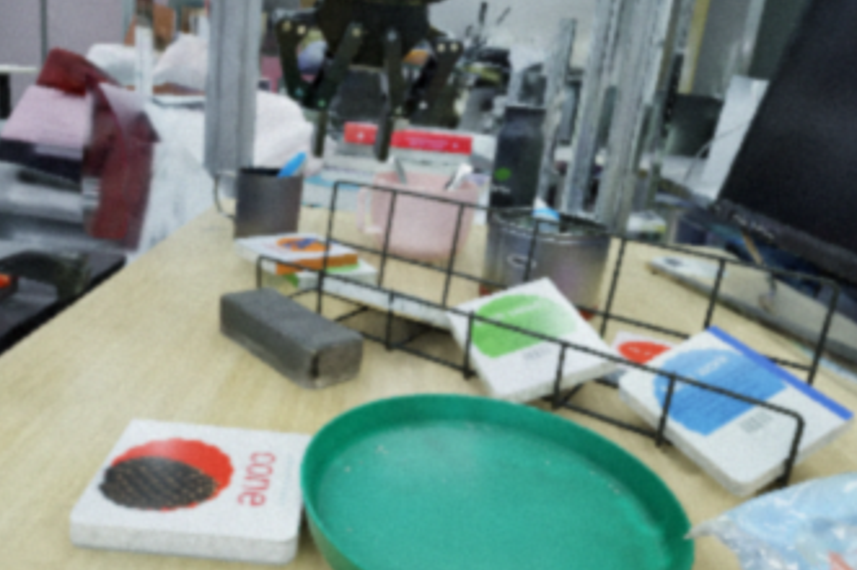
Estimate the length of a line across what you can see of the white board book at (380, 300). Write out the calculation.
True size ≈ 10.3 cm
Edge pixels: (324, 284), (447, 320)
Size in the image = sqrt((447 - 324)^2 + (320 - 284)^2) = 128 px
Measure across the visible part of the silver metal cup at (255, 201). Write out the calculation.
True size ≈ 10.8 cm
Edge pixels: (214, 205), (302, 197)
Size in the image = sqrt((302 - 214)^2 + (205 - 197)^2) = 88 px
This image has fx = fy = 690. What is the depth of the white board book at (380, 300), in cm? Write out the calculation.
Depth = focal length * true size / size in the image = 690 * 10.3 / 128 = 55.5 cm
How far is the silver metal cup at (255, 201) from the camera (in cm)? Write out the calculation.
Depth = focal length * true size / size in the image = 690 * 10.8 / 88 = 84.7 cm
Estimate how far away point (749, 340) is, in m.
0.642
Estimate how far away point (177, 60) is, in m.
1.418
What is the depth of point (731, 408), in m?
0.417
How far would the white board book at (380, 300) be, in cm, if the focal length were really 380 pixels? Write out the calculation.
Depth = focal length * true size / size in the image = 380 * 10.3 / 128 = 30.6 cm
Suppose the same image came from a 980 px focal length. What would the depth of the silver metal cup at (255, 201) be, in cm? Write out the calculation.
Depth = focal length * true size / size in the image = 980 * 10.8 / 88 = 120.3 cm
